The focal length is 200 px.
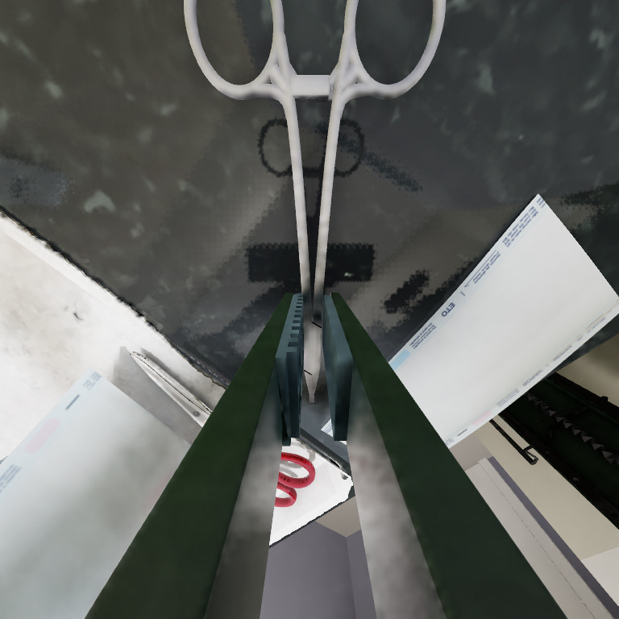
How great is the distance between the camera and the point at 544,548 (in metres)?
1.033

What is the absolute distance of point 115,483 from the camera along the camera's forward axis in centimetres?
12.5

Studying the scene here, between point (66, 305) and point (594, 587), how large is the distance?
2080 mm

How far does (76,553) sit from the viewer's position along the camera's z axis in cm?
10.9

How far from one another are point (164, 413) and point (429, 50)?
0.261 metres

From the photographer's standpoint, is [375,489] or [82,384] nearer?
[375,489]

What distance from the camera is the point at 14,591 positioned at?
0.097 metres

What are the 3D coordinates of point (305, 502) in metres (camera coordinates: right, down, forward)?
(-0.004, 0.193, 0.198)

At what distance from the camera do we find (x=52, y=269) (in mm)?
133

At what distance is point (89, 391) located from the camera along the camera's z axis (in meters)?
0.128

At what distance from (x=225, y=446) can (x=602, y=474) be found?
60.4 cm

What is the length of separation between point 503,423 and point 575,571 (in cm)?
123.8

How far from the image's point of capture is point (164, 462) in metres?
0.142

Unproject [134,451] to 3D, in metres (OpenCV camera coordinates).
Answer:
(-0.118, 0.096, 0.134)

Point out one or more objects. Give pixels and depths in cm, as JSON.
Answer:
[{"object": "red-handled scissors", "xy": [155, 372], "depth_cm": 15.4}, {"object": "silver scissor-handled instrument", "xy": [333, 89], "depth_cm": 5.7}]

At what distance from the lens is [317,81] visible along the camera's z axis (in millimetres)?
55

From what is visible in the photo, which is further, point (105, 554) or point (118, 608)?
point (105, 554)

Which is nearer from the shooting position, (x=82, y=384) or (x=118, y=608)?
(x=118, y=608)
